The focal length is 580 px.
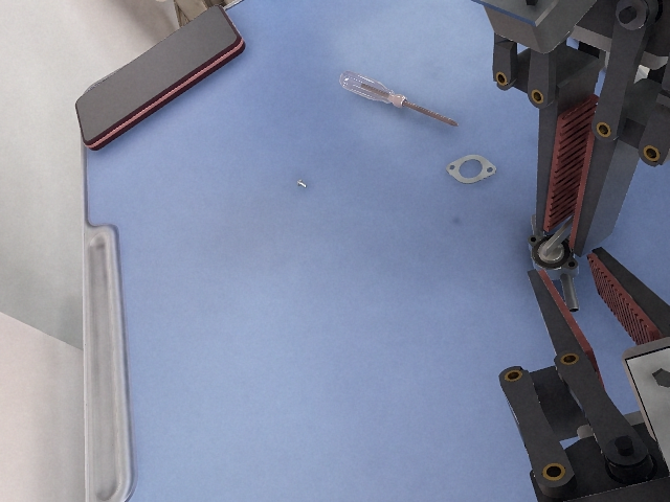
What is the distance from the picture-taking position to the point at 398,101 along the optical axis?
379 mm

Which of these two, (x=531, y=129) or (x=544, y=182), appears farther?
(x=531, y=129)

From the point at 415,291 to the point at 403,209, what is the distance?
5.6cm

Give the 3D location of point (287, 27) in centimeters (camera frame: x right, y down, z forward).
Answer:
(-4.0, -18.8, 48.5)

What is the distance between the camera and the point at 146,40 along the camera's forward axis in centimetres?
132.7

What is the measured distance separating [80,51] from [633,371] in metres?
1.014

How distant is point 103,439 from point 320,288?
0.533 feet

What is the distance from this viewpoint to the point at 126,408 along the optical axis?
0.352m

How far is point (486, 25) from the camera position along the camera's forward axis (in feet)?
1.303

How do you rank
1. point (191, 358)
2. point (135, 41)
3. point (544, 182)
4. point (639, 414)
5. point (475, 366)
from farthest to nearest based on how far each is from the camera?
1. point (135, 41)
2. point (191, 358)
3. point (475, 366)
4. point (544, 182)
5. point (639, 414)

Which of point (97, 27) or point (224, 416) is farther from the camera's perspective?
point (97, 27)

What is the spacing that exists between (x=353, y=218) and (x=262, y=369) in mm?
107

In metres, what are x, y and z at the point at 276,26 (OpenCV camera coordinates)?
(-0.050, -0.192, 0.492)

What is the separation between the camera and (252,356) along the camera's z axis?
337mm

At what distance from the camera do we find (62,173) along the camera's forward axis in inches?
28.27

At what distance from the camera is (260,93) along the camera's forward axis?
0.455m

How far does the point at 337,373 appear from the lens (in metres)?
0.311
